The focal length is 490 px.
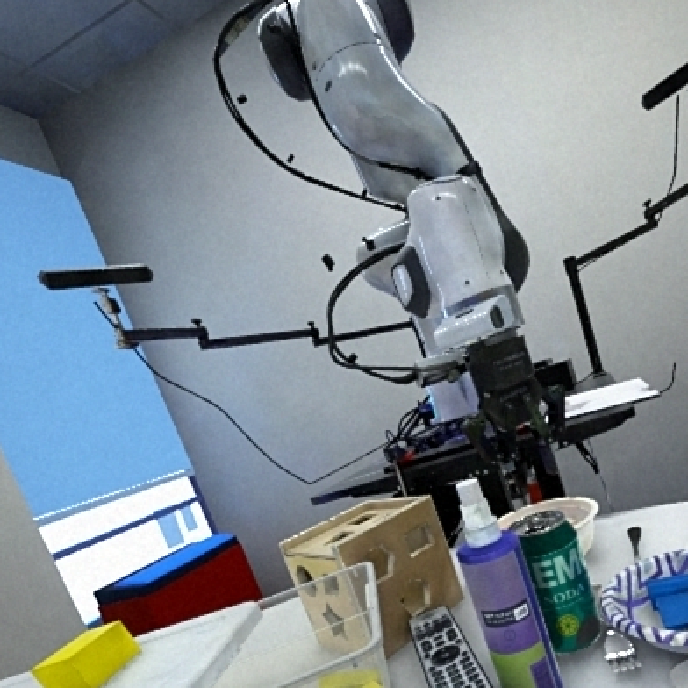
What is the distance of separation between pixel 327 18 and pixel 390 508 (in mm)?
579

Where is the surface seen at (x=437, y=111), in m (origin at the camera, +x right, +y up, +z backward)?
(0.141, 0.278, -0.694)

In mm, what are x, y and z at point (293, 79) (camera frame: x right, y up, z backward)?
(-34, 338, -820)

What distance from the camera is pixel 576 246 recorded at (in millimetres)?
2014

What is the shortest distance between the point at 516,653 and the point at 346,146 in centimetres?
65.7

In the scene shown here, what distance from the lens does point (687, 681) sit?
0.255m

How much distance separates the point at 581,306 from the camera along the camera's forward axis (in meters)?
1.433

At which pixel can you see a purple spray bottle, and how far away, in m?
(488, 585), 0.314 m

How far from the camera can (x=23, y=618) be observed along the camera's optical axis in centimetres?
161.5

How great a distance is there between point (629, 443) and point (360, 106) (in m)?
1.853

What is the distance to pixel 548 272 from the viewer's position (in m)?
2.066

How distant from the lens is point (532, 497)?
0.760 m

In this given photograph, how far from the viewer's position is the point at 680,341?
1801mm

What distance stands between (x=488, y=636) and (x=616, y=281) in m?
1.988

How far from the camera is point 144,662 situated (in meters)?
0.399
